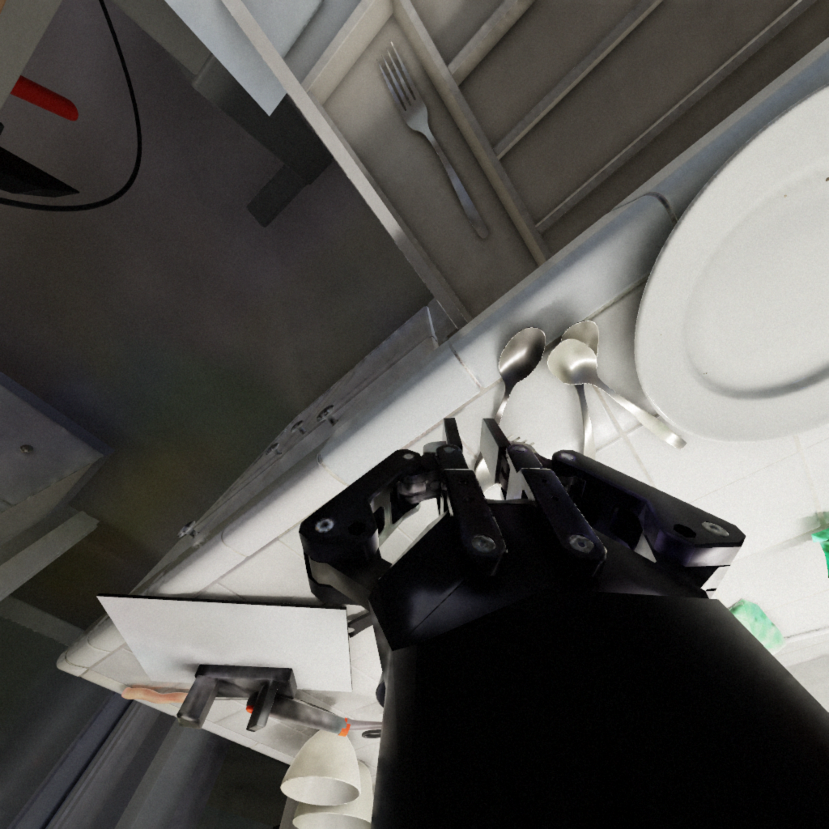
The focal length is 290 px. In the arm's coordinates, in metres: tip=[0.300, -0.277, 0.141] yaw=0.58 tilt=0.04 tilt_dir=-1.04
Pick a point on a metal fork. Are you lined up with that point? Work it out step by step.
Metal fork: pixel (419, 114)
Where the gripper would land: (455, 396)
Offset right in the image: about -0.030 m
Offset up in the image: about 0.241 m
Image right, in the arm's axes = (cos(yaw), sin(yaw)) = (cos(0.58), sin(0.58)) = (0.836, 0.548)
Image up, in the arm's axes = (-sin(yaw), cos(yaw)) = (-0.548, 0.836)
Move = offset right * image right + offset up * image up = -0.030 * (0.836, 0.548) + 0.241 * (-0.548, 0.836) = (-0.157, 0.185) m
New position = tip + move = (0.300, -0.277) + (-0.157, 0.185) = (0.143, -0.092) m
Length of the move = sqrt((-0.157)^2 + 0.185^2) = 0.243 m
Lined up (within 0.02 m)? 0.243 >= 0.02, so no
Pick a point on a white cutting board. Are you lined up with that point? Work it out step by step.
White cutting board: pixel (247, 629)
Where the gripper would land: (455, 396)
Offset right in the image: about -0.243 m
Offset up in the image: about -0.309 m
Image right, in the arm's axes = (cos(yaw), sin(yaw)) = (cos(0.58), sin(0.58)) = (0.836, 0.548)
Image up, in the arm's axes = (-sin(yaw), cos(yaw)) = (-0.548, 0.836)
Move = offset right * image right + offset up * image up = -0.243 * (0.836, 0.548) + (-0.309) * (-0.548, 0.836) = (-0.034, -0.391) m
New position = tip + move = (0.300, -0.277) + (-0.034, -0.391) = (0.266, -0.668) m
Length of the move = sqrt((-0.034)^2 + (-0.391)^2) = 0.392 m
Lined up (within 0.02 m)? 0.392 >= 0.02, so no
